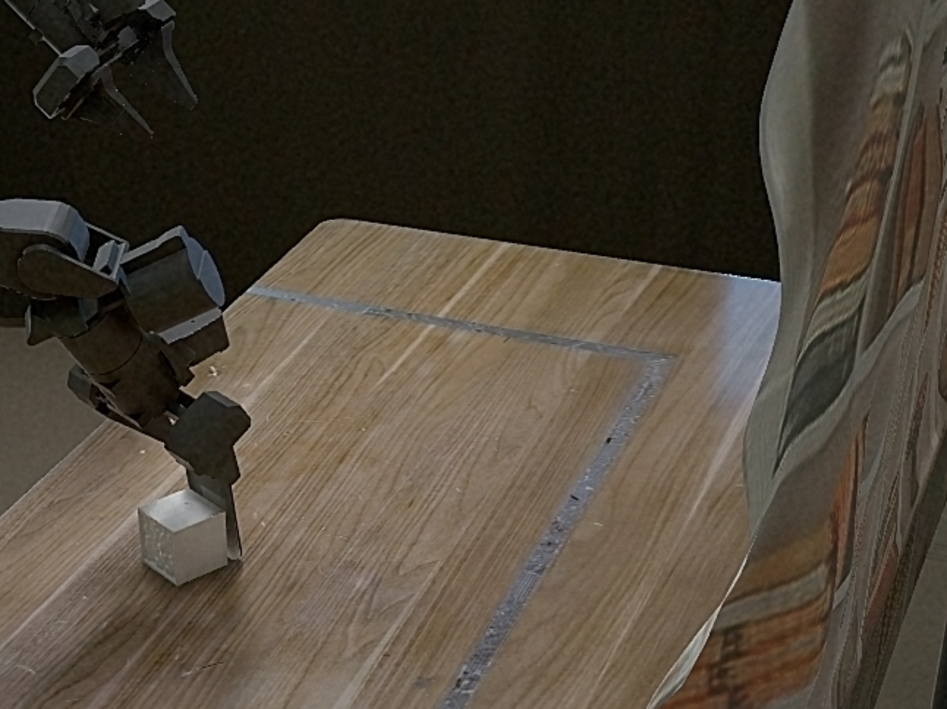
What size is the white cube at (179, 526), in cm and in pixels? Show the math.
Real size ≈ 7.3 cm
Edges: (167, 496), (199, 575)
Size in the image = √((199 - 167)² + (575 - 496)²) = 85 px
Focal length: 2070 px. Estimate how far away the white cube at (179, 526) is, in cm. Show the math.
Depth = focal length · real size / size in the image = 2070 · 7.3 / 85 = 177.8 cm
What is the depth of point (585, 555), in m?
1.758
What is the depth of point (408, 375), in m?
2.057
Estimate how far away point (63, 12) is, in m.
1.846
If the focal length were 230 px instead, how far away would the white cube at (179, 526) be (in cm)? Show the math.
Depth = focal length · real size / size in the image = 230 · 7.3 / 85 = 19.8 cm
